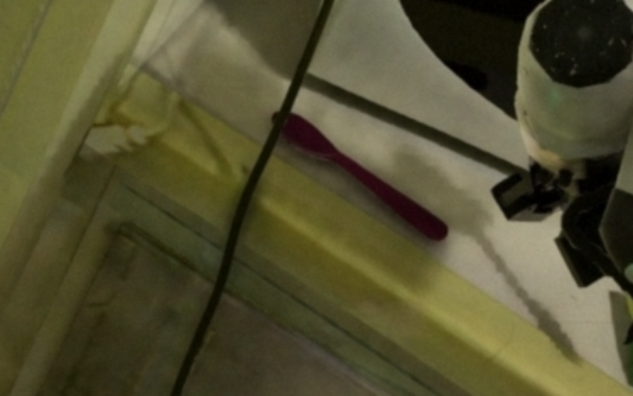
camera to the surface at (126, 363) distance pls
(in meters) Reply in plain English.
I'd say 2.88 m.
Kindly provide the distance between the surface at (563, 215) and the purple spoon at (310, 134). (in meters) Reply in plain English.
Roughly 0.34 m.
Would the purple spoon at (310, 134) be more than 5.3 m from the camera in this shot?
No.
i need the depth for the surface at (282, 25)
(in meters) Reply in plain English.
2.90 m, roughly.
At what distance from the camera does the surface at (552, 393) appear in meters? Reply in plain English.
It's about 2.71 m away.
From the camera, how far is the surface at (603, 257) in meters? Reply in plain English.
It's 2.50 m away.
